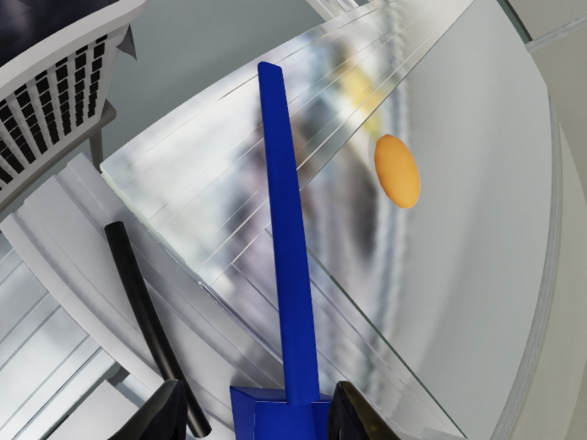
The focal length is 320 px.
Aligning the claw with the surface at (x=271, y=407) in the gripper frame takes 0.007 metres to the right and 0.074 metres down.
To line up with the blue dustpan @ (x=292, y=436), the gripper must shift right.
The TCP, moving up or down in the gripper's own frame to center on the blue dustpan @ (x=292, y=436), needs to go 0.094 metres down.
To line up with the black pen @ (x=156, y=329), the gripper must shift left.
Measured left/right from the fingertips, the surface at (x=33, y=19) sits 0.158 metres to the left.
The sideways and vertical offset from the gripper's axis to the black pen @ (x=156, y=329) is 0.048 metres to the left and 0.013 metres down.
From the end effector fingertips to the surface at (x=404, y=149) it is 0.195 metres.
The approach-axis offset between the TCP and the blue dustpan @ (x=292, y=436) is 0.041 metres.
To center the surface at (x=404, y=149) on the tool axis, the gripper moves 0.105 metres to the right and 0.056 metres up.
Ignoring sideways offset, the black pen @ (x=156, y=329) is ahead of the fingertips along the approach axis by 0.048 metres.
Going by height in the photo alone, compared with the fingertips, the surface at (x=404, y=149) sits higher.
